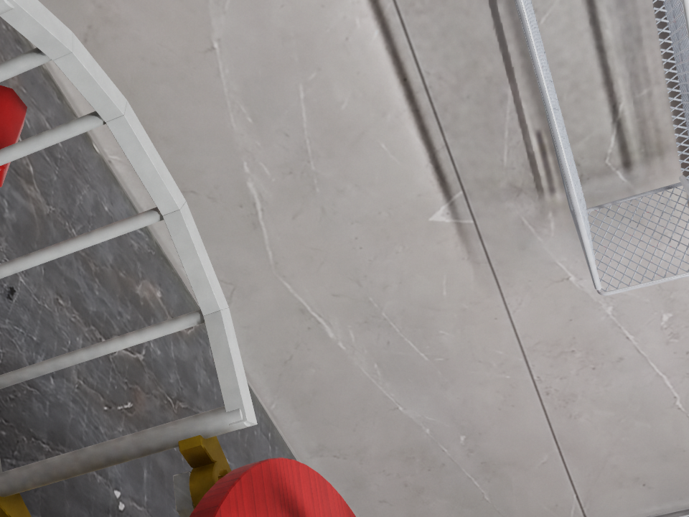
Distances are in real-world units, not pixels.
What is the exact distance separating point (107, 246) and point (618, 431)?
52.5 cm

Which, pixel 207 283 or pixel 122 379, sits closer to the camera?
pixel 207 283

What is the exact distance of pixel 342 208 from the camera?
0.659 metres

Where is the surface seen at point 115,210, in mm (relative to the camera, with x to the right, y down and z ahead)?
(-158, -33, 577)

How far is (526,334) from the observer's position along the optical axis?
74.1 cm

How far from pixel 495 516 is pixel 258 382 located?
31.1 centimetres

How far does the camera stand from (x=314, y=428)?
2.631ft

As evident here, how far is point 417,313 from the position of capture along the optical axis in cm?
72.4

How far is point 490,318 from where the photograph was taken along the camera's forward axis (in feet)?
2.391

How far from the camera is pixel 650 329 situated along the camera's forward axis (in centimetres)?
73.8

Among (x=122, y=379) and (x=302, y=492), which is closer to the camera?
(x=302, y=492)

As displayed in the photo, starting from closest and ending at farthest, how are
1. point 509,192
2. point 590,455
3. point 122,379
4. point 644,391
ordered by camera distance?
point 122,379 → point 509,192 → point 644,391 → point 590,455

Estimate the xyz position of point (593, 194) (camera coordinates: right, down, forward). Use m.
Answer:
(0.193, -0.049, 0.655)

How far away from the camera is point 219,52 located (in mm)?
580

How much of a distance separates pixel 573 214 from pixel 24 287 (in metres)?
0.383

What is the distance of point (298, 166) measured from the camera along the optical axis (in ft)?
2.085

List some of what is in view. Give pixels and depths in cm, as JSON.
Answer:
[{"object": "white wire basket", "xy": [680, 9], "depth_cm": 46.3}]

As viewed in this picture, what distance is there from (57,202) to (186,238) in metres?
0.331
